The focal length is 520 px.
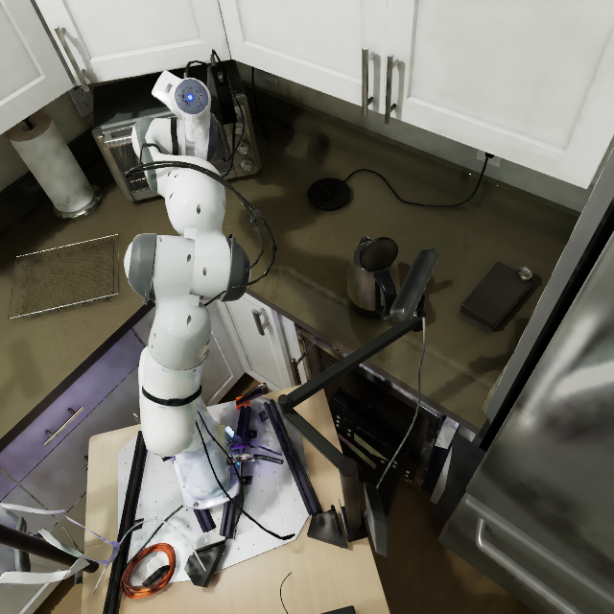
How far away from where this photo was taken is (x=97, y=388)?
148.8 centimetres

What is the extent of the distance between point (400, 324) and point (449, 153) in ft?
2.315

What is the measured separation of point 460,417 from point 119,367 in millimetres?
973

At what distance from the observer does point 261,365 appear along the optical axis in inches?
79.16

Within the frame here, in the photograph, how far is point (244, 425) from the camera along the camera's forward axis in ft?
4.604

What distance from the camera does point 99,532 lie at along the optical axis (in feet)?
4.296

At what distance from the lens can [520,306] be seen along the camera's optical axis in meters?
1.344

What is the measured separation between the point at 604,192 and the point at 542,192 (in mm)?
851

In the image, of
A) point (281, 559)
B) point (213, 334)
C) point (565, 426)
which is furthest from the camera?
point (213, 334)

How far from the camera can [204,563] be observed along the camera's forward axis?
1.203 metres

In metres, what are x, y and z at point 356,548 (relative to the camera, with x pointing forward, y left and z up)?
(1.232, -0.118, -0.577)

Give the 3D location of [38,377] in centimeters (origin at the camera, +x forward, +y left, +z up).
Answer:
(136.0, 70.8, -18.6)

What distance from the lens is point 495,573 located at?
1645 mm

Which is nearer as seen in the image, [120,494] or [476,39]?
[476,39]

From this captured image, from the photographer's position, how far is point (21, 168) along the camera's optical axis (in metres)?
1.650

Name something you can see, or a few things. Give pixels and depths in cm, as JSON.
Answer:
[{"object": "drawer", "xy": [96, 381], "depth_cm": 147.1}, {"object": "paper towel roll", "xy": [62, 177], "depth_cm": 156.3}]

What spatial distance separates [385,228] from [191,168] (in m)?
0.757

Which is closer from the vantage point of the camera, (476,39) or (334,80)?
(476,39)
